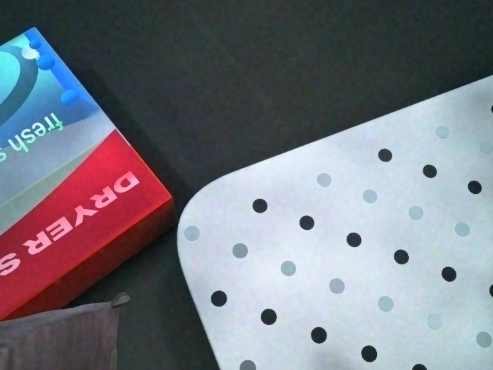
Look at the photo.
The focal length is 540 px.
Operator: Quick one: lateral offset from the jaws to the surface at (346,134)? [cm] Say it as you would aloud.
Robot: Two centimetres right.
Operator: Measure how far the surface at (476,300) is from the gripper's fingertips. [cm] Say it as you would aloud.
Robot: Eleven centimetres.
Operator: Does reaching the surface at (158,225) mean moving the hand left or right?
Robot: Left.
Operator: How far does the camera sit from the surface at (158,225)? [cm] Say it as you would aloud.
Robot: Eighteen centimetres.
